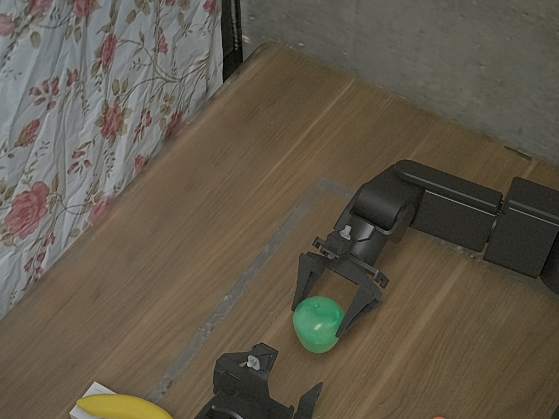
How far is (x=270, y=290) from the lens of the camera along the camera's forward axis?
66.72 inches

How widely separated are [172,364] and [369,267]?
0.339 metres

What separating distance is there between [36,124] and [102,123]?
0.166m

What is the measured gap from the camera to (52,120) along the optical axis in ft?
5.134

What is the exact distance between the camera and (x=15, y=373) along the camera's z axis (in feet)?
5.295

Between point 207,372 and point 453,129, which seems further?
point 453,129

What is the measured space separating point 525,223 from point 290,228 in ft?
1.365

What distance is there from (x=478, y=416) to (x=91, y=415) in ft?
1.738

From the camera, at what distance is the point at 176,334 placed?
165.0cm

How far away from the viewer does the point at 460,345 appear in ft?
5.348

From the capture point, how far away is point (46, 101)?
1.533 m

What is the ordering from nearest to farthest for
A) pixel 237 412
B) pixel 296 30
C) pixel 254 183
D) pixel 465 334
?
pixel 237 412 → pixel 465 334 → pixel 254 183 → pixel 296 30

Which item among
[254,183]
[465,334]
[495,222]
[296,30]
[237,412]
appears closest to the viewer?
[237,412]

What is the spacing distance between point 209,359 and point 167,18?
52.9 cm

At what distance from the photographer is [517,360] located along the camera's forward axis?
1613 millimetres

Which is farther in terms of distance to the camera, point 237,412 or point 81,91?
point 81,91

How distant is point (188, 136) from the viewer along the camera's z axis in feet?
6.201

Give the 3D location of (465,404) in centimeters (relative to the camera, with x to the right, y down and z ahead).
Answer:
(25.7, 27.0, 157.1)

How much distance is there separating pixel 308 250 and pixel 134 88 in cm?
36.3

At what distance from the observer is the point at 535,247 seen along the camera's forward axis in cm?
149.2

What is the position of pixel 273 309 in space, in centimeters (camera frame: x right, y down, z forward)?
(-0.8, 14.7, 167.4)

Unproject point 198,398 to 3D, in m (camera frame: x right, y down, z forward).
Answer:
(-0.113, 0.264, 1.584)
